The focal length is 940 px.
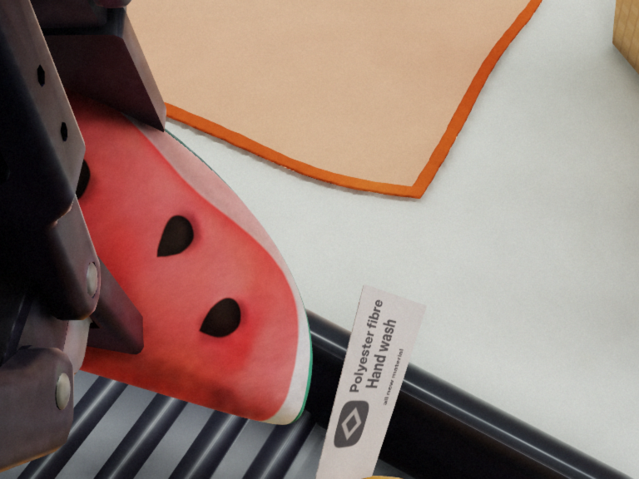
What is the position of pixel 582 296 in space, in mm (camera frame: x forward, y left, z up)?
(313, -88, -19)

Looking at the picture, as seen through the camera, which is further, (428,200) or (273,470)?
(428,200)

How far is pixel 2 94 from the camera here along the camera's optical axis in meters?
0.101

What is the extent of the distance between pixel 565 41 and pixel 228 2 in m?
0.140

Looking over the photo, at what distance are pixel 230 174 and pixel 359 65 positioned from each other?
0.075 meters

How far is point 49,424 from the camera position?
0.393 feet

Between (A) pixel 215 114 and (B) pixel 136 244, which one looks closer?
(B) pixel 136 244

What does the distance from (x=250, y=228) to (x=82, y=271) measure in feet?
0.234

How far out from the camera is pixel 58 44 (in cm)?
16.7

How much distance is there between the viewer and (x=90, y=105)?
0.182 metres

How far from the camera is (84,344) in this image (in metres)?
0.151

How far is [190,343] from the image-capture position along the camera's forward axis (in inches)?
7.19

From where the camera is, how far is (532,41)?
386 millimetres

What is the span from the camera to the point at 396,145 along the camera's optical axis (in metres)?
0.342

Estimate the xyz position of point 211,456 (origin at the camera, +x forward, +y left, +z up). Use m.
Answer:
(0.262, 0.030, -0.060)

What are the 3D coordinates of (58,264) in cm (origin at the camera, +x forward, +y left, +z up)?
(12.5, 3.5, -0.3)

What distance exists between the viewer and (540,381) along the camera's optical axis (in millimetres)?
292

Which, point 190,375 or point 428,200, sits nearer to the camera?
point 190,375

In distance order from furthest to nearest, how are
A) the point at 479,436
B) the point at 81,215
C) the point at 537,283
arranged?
the point at 537,283, the point at 479,436, the point at 81,215

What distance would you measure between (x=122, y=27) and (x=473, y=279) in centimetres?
17.7

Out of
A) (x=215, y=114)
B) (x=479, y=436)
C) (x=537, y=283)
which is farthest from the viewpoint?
(x=215, y=114)

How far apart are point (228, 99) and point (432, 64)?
0.273ft

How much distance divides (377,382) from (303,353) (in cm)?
2.2
